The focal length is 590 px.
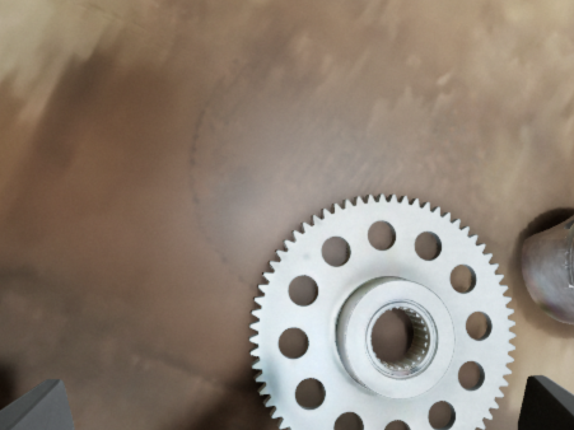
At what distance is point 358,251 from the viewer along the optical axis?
222 mm

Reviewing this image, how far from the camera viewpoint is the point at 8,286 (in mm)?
201

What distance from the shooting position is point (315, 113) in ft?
0.74

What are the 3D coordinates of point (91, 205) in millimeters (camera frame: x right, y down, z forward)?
(-69, -3, 208)

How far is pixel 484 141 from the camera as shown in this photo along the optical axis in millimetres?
240

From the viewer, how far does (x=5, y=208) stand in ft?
0.66

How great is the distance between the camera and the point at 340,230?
22.1cm

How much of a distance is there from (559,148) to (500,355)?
91 mm

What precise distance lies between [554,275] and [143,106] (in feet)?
0.54

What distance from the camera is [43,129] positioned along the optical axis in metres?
0.21

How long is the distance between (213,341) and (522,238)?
131 millimetres

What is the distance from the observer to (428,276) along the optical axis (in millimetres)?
227

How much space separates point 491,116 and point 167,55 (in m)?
0.13

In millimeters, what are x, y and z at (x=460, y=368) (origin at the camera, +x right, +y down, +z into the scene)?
(68, 60, 232)

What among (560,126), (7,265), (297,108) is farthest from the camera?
(560,126)

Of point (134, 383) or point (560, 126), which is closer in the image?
point (134, 383)

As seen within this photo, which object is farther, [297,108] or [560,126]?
[560,126]
